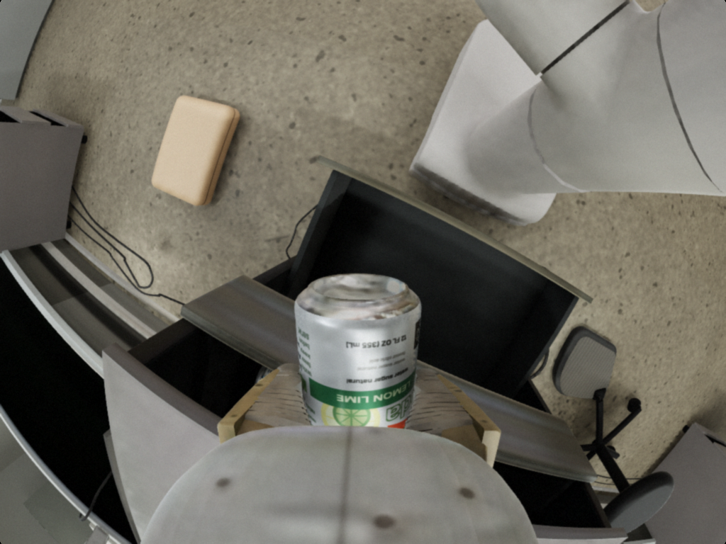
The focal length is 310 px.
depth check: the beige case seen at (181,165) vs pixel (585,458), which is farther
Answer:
The beige case seen at (181,165)
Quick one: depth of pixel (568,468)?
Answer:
Approx. 29.2 cm
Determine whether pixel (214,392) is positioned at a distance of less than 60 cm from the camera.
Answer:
Yes
